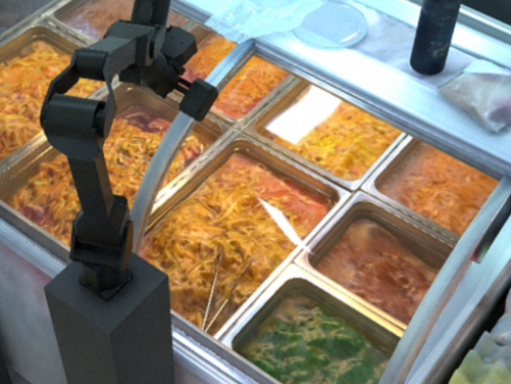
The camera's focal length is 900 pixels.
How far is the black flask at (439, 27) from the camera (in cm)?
155.0
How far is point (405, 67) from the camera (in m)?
1.616
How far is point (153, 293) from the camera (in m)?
1.432
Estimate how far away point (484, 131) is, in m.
1.517
